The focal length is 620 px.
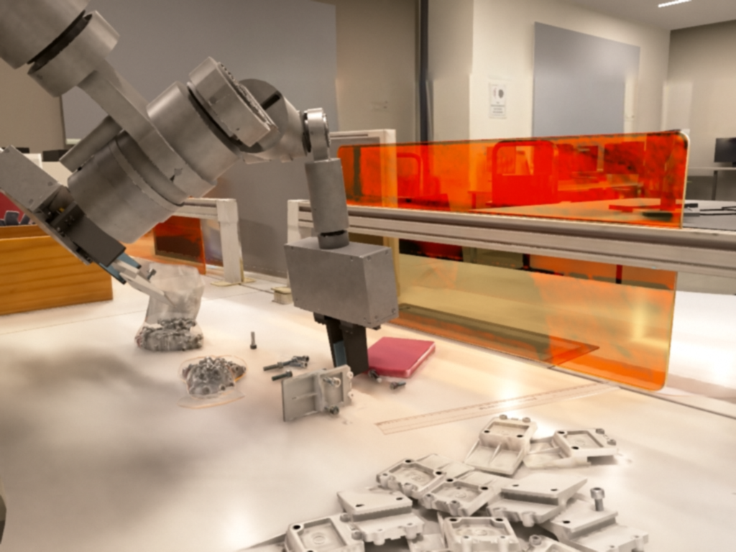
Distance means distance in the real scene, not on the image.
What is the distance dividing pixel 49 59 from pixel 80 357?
1.984ft

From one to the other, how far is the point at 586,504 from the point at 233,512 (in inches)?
10.76

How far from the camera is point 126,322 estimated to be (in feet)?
3.556

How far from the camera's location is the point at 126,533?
1.507 feet

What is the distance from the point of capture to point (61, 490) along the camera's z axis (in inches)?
20.55

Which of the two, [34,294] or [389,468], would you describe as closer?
[389,468]

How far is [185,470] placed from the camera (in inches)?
21.79

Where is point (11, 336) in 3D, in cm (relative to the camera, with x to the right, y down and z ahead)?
(-57.8, 9.9, 100.1)

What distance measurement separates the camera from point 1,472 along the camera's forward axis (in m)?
0.554

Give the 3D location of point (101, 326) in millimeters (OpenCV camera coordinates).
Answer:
(-457, 87, 1057)

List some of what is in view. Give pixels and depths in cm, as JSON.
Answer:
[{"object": "clear ruler", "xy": [413, 423], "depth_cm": 64.0}, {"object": "pink box", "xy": [414, 351], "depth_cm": 85.0}, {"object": "bracket", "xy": [336, 391], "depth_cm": 68.7}]

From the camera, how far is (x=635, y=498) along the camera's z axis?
1.633 ft

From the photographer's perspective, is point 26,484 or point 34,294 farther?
point 34,294

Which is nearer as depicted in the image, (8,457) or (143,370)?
(8,457)

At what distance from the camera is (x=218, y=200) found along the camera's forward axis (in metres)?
1.393

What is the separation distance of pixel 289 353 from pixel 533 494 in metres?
0.491

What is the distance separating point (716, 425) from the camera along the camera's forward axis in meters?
0.631

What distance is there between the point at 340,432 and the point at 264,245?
879 mm
